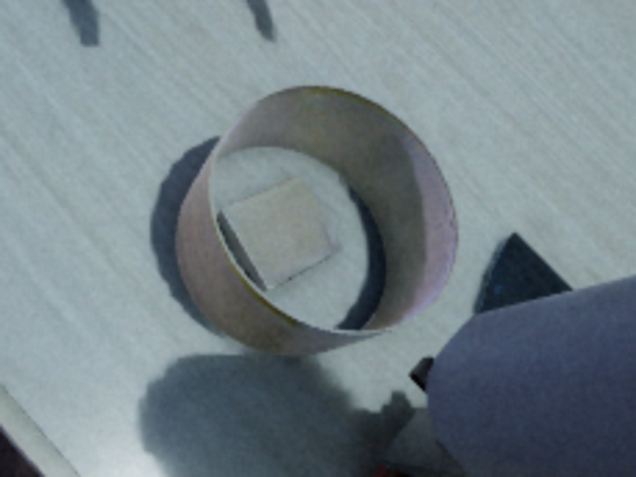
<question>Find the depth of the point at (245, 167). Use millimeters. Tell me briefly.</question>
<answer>Estimated at 334 millimetres.</answer>
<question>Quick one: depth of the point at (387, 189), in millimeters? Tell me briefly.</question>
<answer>Maybe 338 millimetres.</answer>
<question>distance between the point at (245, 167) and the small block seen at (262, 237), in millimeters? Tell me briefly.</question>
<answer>Approximately 43 millimetres.</answer>
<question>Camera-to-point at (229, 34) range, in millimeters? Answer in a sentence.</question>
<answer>The depth is 358 millimetres.</answer>
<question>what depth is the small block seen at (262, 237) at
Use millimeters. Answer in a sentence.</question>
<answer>Its depth is about 312 millimetres.</answer>
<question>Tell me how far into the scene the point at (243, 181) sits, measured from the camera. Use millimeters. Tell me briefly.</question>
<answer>About 331 millimetres.</answer>
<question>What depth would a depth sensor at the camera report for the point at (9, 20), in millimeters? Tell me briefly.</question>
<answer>Maybe 306 millimetres.</answer>
